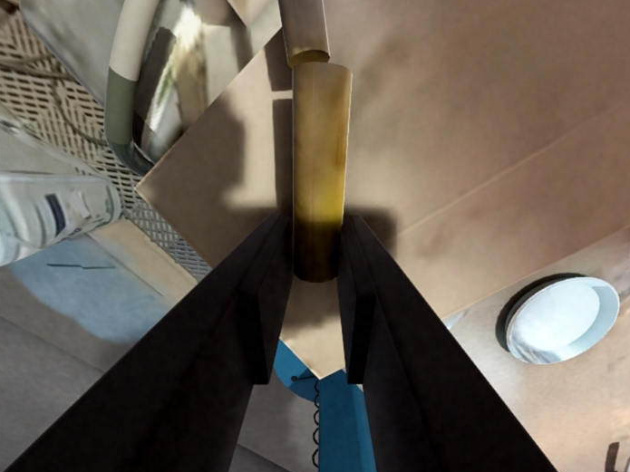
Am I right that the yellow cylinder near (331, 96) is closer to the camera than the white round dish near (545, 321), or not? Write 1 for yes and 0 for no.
1
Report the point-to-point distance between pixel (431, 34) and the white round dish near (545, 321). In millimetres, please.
Approximately 231 mm.
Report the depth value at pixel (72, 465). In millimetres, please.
Its depth is about 15 mm.
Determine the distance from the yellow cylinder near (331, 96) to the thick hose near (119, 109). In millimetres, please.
It comes to 119 mm.
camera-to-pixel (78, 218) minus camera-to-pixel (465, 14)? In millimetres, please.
My estimate is 714 mm.
